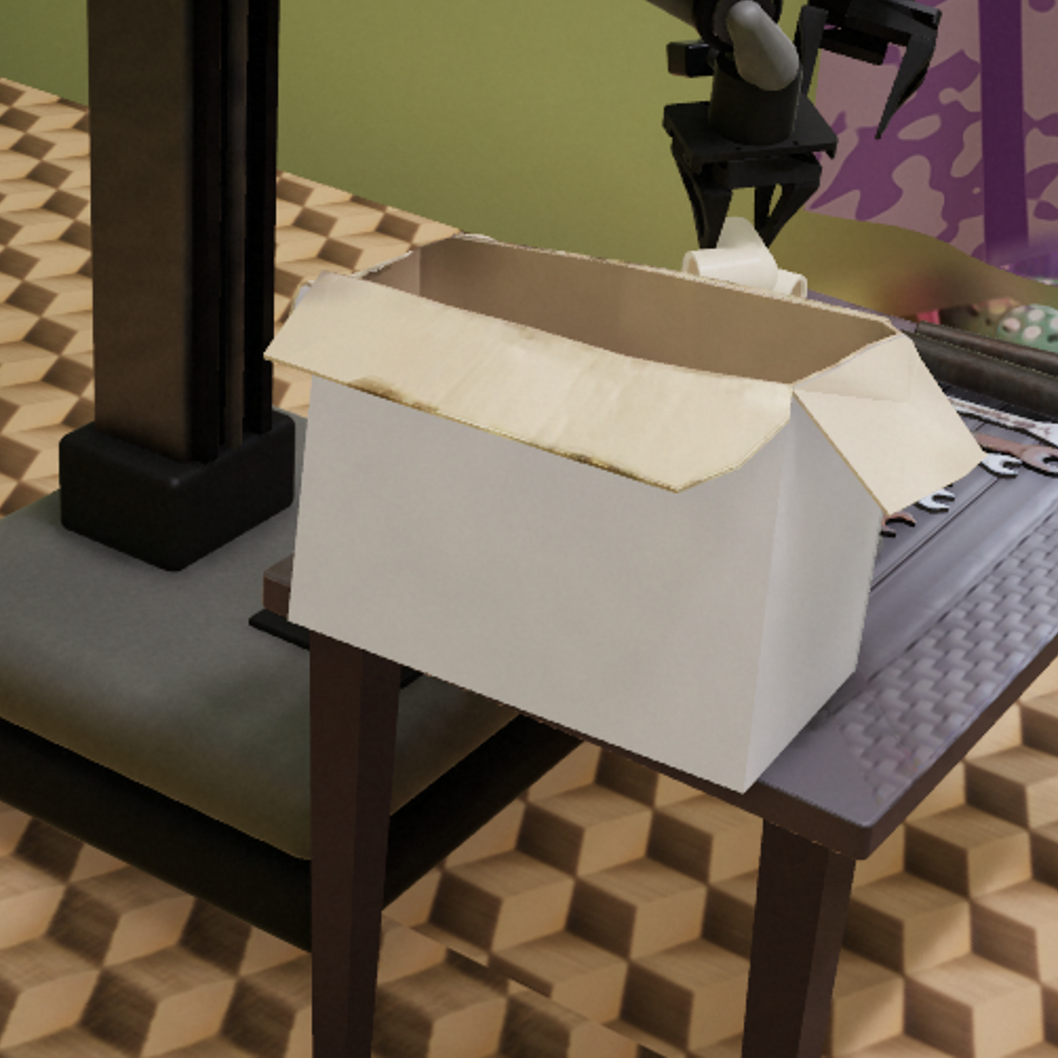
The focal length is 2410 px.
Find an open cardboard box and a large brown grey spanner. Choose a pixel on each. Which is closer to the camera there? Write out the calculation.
Open cardboard box: at (605, 565), depth: about 134.7 cm
Large brown grey spanner: at (1027, 454), depth: about 173.1 cm
Depths: 134.7 < 173.1
Closer: open cardboard box
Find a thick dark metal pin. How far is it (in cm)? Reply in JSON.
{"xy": [968, 378], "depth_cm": 181.0}
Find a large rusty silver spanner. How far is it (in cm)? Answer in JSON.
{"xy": [1035, 428], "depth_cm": 177.1}
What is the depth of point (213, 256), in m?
1.860
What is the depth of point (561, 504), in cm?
135.3
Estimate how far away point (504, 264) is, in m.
1.476
